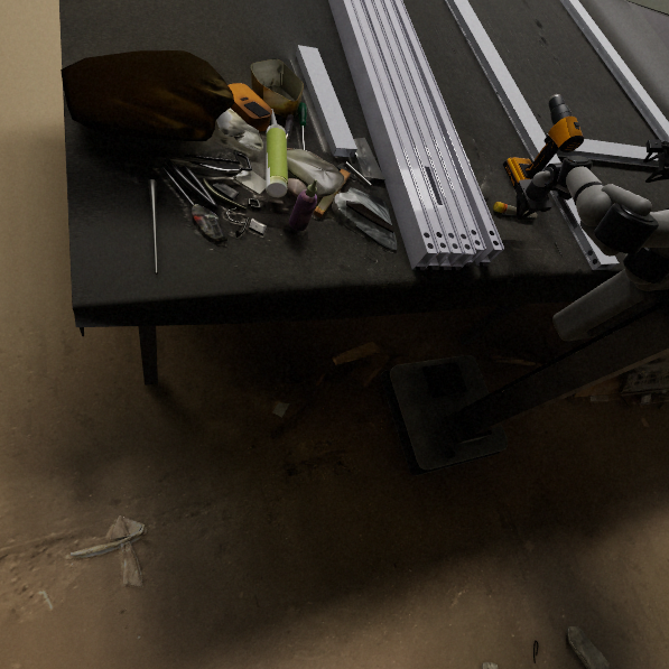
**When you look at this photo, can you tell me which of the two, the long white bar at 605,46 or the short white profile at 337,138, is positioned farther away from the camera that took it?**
The long white bar.

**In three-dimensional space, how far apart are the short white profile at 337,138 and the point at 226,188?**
0.37m.

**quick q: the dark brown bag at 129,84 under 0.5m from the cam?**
No.

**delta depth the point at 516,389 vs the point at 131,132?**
0.62m.

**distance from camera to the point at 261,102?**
1.18m.

